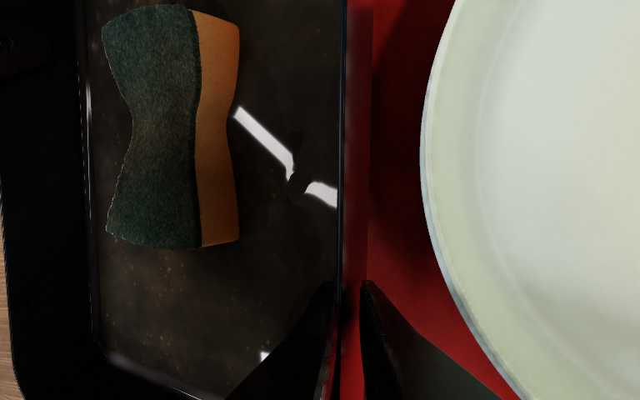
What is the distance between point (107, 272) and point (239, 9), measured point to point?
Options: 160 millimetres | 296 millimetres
160 millimetres
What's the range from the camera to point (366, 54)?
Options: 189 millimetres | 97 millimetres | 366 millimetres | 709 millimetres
97 millimetres
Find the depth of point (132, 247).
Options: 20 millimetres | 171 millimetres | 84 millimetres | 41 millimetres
171 millimetres
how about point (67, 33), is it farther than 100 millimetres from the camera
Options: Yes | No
Yes
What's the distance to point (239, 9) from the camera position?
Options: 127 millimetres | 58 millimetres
127 millimetres
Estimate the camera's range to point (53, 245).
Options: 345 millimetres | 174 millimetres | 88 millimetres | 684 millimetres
174 millimetres
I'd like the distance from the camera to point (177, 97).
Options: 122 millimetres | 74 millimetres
122 millimetres
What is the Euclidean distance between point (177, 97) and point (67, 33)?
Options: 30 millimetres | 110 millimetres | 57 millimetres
110 millimetres
